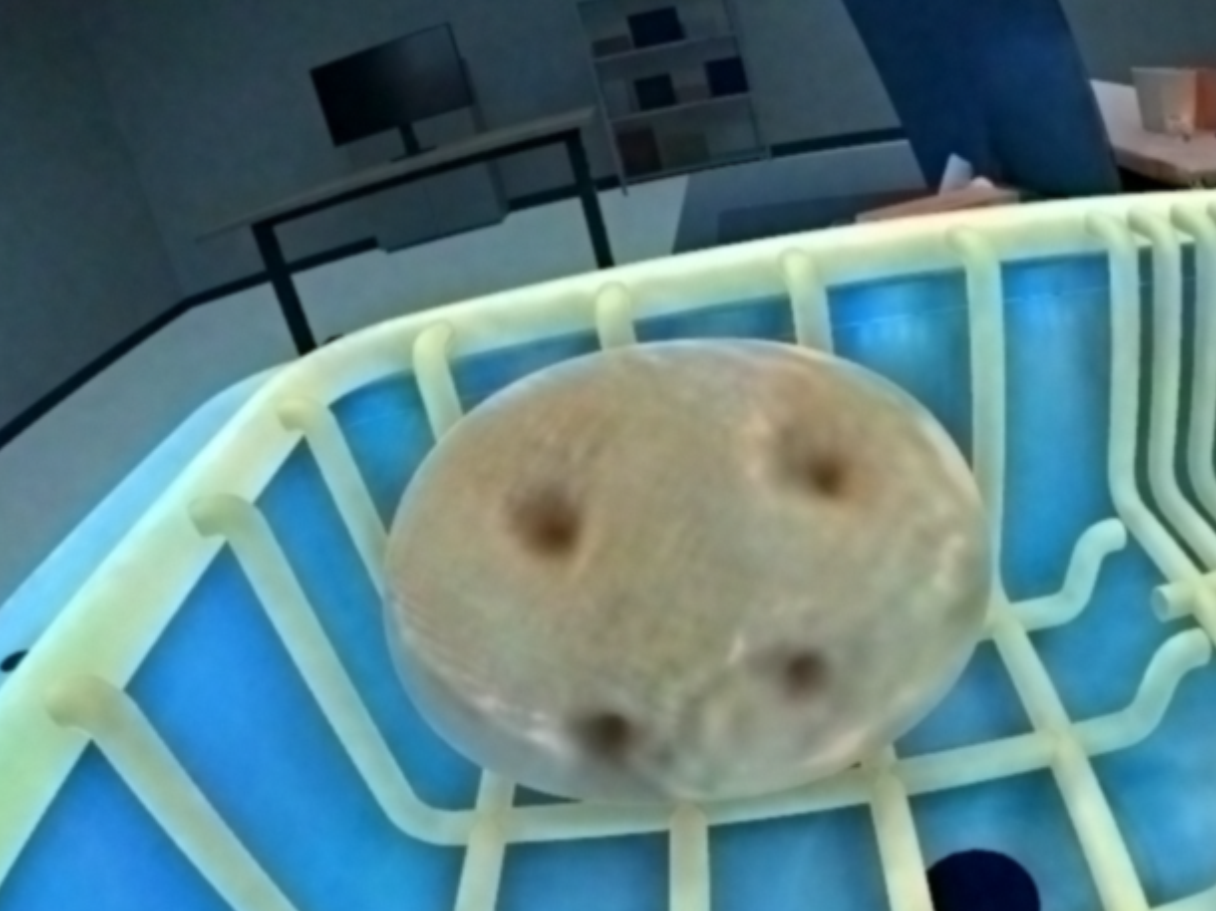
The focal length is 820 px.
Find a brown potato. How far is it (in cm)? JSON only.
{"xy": [674, 545], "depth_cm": 7.7}
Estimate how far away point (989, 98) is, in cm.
57.8
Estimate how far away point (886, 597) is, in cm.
7.5
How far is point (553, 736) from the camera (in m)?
0.08
